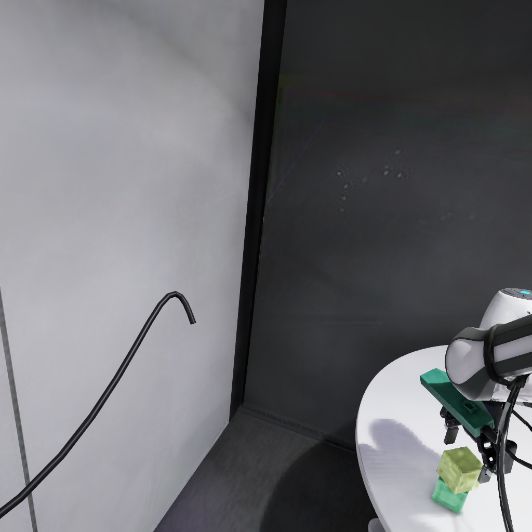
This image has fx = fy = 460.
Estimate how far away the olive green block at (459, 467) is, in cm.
80.7
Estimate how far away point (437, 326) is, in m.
1.62
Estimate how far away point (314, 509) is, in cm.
167.9
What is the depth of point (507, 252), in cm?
145.3
